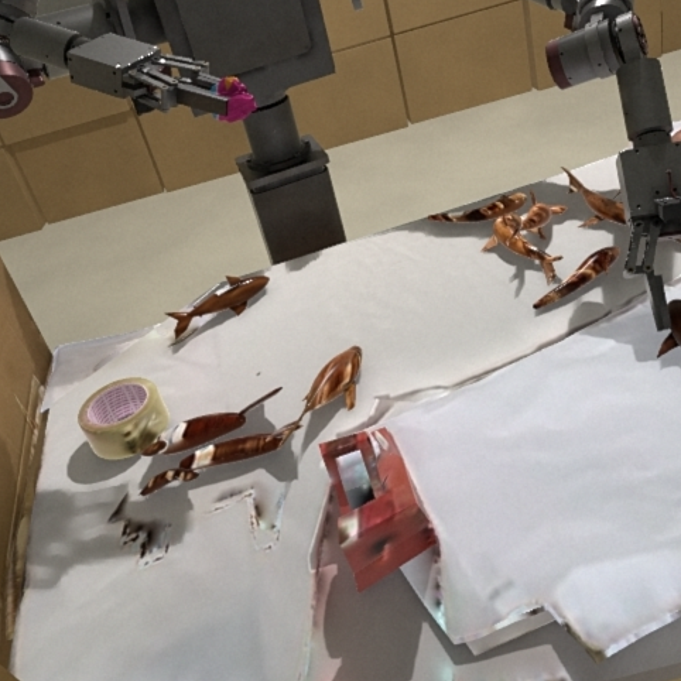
Query: How far does the spot at (585, 512) lie from the point of view of this shot?
1) 42.5 centimetres
2) 168.5 centimetres
3) 106.5 centimetres
4) 67.3 centimetres
Result: 4) 67.3 centimetres
Query: Compared with the spot at (581, 352), is the spot at (370, 455) farther from the camera?
1) Yes
2) No
Result: 2) No
Query: What is the depth value of the spot at (599, 407)?
1) 125.8 centimetres
2) 203.2 centimetres
3) 77.8 centimetres
Result: 3) 77.8 centimetres
Query: Determine whether the spot at (431, 478) is positioned at a distance of less than 130 centimetres from the camera.
1) Yes
2) No
Result: 1) Yes
Query: I'd like the distance from the camera to the spot at (591, 544).
1) 118.6 centimetres
2) 34.7 centimetres
3) 64.2 centimetres
Result: 3) 64.2 centimetres
